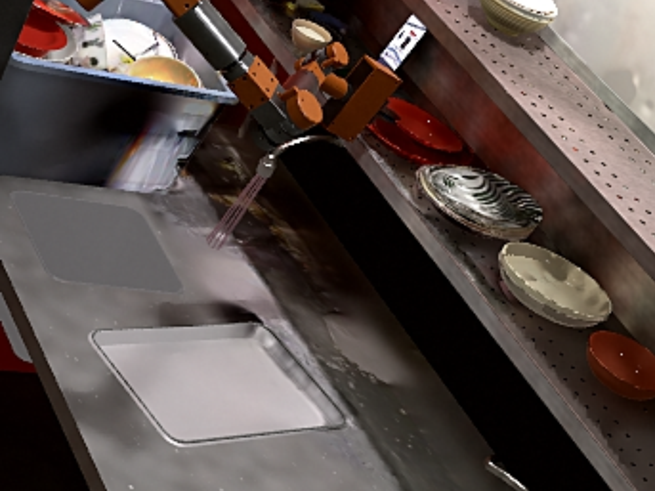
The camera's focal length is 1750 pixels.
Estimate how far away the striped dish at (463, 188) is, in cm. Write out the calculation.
Actual size ≈ 19.5 cm
Edges: (426, 168), (515, 213)
Size in the image = sqrt((515 - 426)^2 + (213 - 168)^2) = 100 px
Distance = focal length * actual size / size in the image = 1750 * 19.5 / 100 = 341.2 cm
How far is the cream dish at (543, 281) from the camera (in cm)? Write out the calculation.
Actual size ≈ 23.2 cm
Edges: (502, 251), (610, 313)
Size in the image = sqrt((610 - 502)^2 + (313 - 251)^2) = 125 px
Distance = focal length * actual size / size in the image = 1750 * 23.2 / 125 = 324.8 cm
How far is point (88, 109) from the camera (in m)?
3.593
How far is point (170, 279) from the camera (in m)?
3.612
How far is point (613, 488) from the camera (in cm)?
288.8
